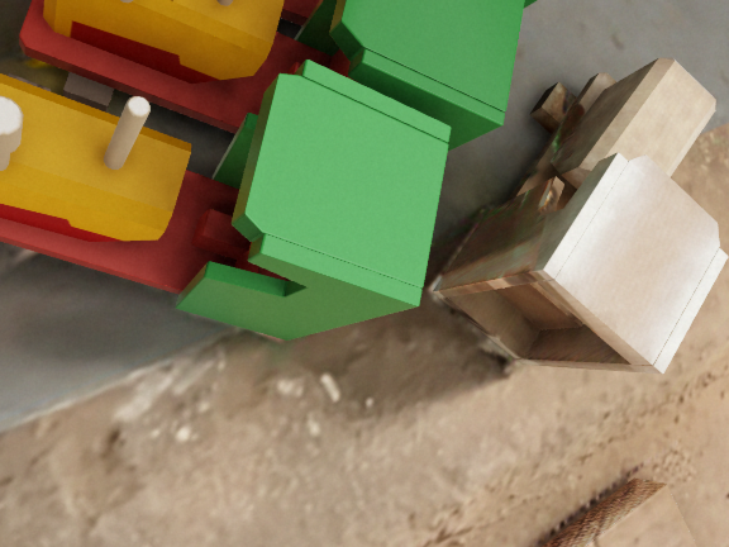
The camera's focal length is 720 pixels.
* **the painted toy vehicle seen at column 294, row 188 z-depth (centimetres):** 32.0
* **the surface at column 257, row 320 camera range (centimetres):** 44.0
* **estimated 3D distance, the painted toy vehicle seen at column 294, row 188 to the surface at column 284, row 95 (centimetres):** 4.2
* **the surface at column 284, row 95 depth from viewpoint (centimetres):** 32.3
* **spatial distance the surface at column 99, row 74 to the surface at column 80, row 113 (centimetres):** 9.3
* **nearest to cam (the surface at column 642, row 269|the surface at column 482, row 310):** surface at column 642, row 269
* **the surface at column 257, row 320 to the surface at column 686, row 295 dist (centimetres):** 25.0
